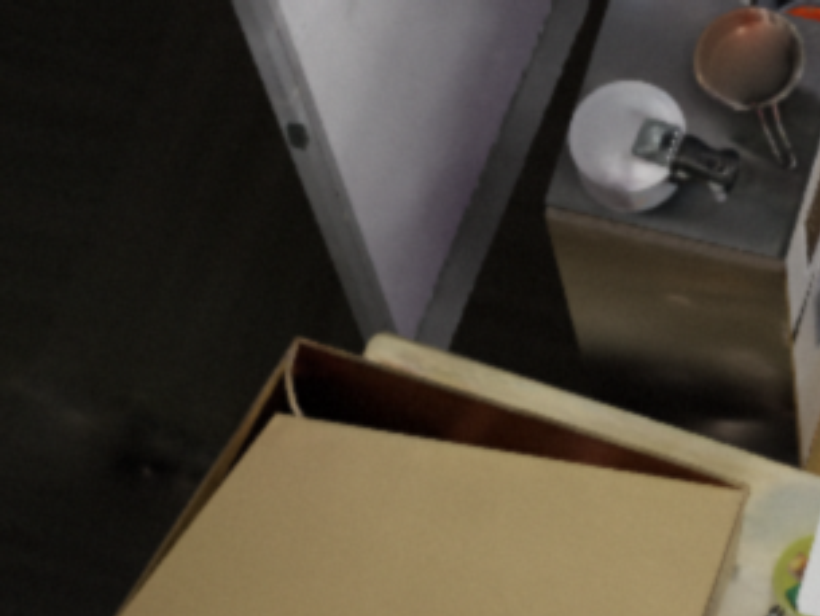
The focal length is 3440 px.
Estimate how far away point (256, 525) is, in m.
4.082
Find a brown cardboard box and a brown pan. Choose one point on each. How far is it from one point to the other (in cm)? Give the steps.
Brown cardboard box: at (361, 560), depth ≈ 406.0 cm
Brown pan: at (740, 57), depth ≈ 401.0 cm
Difference in the image plane ≈ 73.9 cm
Depth difference = 406.0 − 401.0 = 5.0 cm
Total distance = √(difference in the image plane² + depth difference²) = √(73.9² + 5.0²) = 74.1 cm
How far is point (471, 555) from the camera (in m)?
4.055
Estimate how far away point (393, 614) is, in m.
4.037
